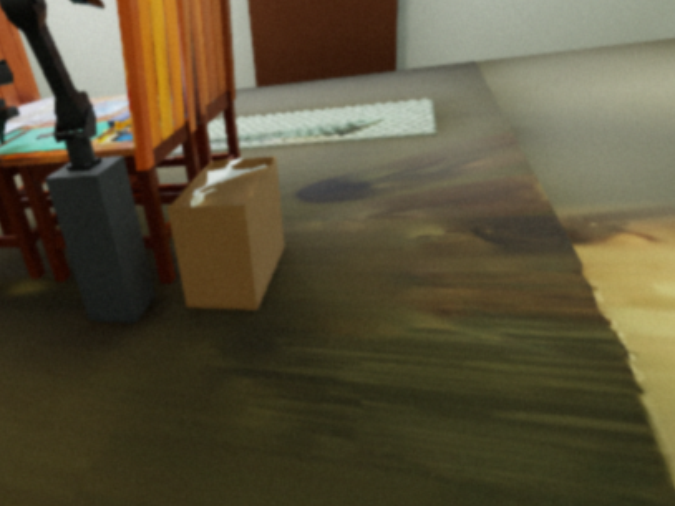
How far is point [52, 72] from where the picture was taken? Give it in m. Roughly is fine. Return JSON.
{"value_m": 1.1}

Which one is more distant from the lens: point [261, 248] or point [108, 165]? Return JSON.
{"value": "point [261, 248]"}

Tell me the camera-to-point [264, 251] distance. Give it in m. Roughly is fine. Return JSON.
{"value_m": 1.4}

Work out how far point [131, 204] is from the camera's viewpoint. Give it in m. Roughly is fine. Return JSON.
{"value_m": 1.3}

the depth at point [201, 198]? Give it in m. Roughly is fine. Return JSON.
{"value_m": 1.3}

